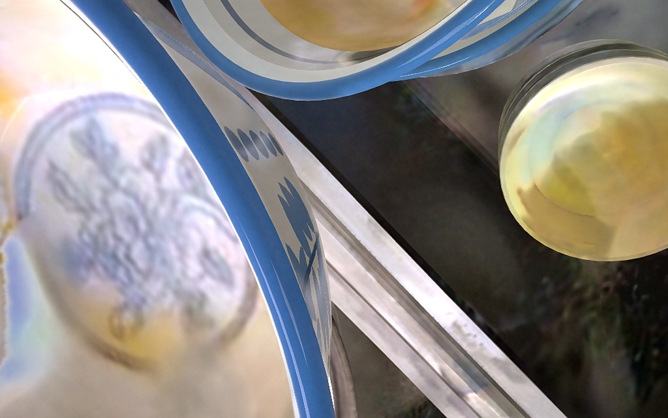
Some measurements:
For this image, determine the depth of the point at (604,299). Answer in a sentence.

The point at (604,299) is at a depth of 38.8 centimetres.

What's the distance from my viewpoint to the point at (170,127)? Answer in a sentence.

From the viewpoint of this photo, the point at (170,127) is 17.1 centimetres away.

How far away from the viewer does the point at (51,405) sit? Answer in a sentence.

By my estimate, the point at (51,405) is 20.7 centimetres from the camera.

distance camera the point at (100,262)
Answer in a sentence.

Along the camera's viewing axis, the point at (100,262) is 20.0 centimetres out.

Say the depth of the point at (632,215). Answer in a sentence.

In camera coordinates, the point at (632,215) has a depth of 33.3 centimetres.

